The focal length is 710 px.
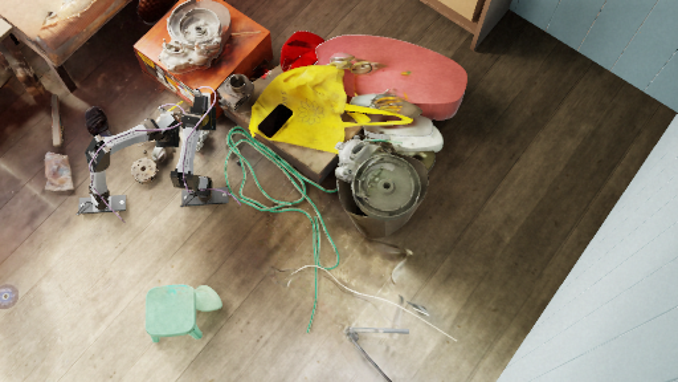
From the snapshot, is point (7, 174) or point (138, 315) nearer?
point (138, 315)

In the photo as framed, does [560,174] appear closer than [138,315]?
No

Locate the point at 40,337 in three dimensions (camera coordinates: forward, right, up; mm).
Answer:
(2974, -1257, -616)

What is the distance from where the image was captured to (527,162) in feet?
10.900

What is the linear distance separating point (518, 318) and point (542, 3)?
154.8 centimetres

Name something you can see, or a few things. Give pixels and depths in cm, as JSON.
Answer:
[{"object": "yellow cloth bag", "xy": [301, 90], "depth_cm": 319.8}, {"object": "metal engine housing", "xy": [193, 48], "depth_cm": 318.4}, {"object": "grey engine crankcase", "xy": [393, 185], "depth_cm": 305.7}, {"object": "green low plastic stool", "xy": [164, 305], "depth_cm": 289.7}, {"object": "large pink rounded slab", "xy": [424, 77], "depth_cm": 322.4}, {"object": "metal hub", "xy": [143, 166], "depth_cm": 323.4}]

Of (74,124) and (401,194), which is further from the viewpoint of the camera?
(74,124)

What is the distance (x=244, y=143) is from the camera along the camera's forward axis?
10.943 feet

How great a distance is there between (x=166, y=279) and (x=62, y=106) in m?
1.025

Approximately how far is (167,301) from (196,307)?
121 mm

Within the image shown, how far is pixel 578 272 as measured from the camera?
2861 mm

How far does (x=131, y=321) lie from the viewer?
3006 mm

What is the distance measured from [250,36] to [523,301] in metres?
1.723

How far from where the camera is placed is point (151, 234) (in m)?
3.157

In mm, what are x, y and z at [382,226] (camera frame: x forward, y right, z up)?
(3092, 188, -154)

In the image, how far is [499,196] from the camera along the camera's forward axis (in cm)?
325.3

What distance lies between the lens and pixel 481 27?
3.367m

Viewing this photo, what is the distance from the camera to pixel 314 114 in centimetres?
323.1
